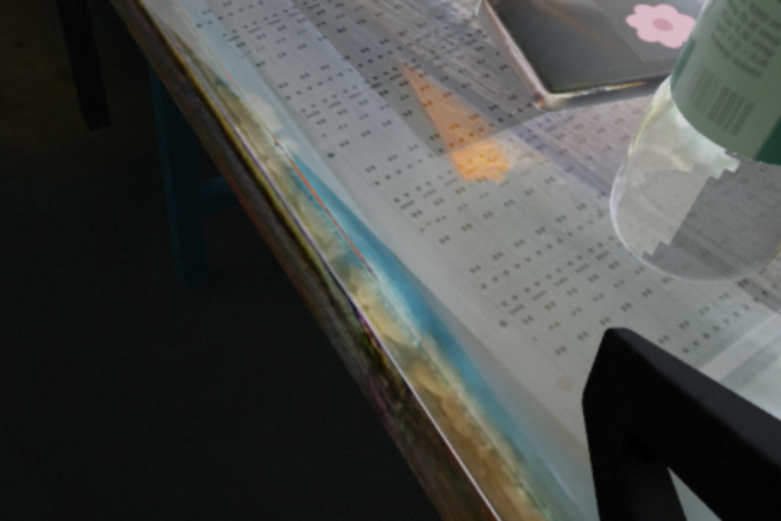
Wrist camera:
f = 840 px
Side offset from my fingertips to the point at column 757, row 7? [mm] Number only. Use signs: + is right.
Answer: 125
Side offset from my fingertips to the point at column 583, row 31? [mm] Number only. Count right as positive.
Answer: 126
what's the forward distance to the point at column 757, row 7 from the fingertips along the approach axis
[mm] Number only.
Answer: 140
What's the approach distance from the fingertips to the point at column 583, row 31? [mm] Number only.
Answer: 277
